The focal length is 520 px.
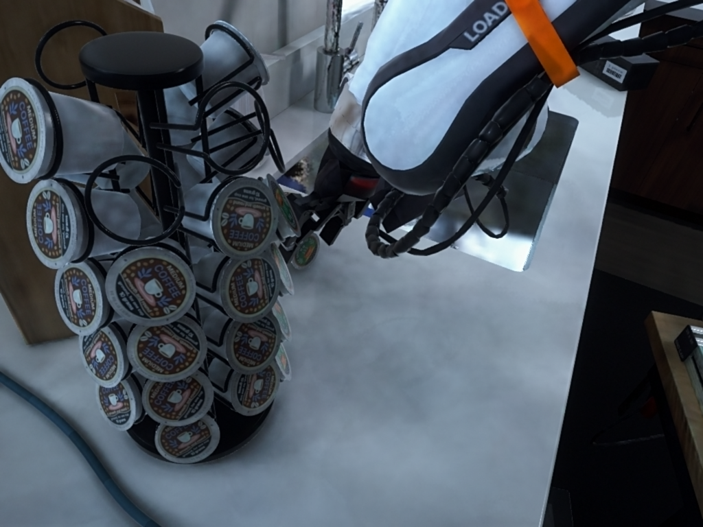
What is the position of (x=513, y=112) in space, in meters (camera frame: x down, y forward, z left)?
(-0.090, 0.309, -0.097)

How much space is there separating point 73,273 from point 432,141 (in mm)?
247

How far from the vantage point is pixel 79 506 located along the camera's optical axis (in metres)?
0.43

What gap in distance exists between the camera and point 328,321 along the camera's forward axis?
604mm

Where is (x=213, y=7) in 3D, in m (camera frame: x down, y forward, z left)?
(-0.369, 0.745, 0.198)

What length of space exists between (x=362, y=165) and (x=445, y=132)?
0.18 metres

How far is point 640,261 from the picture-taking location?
84.95 inches

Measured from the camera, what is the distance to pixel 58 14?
0.36 metres

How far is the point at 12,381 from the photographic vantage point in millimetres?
500

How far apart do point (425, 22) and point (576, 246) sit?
0.46 m

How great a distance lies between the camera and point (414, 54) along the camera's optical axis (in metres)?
0.35

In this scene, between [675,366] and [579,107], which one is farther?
[579,107]

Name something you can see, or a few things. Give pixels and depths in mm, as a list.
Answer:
- black coffee pod rack (130, 66): 272 mm

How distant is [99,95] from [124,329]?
0.18 metres

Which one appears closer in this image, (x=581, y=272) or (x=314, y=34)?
(x=581, y=272)

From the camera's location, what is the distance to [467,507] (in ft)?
1.50

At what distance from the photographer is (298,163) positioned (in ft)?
2.92

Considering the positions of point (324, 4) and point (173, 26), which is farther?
point (324, 4)
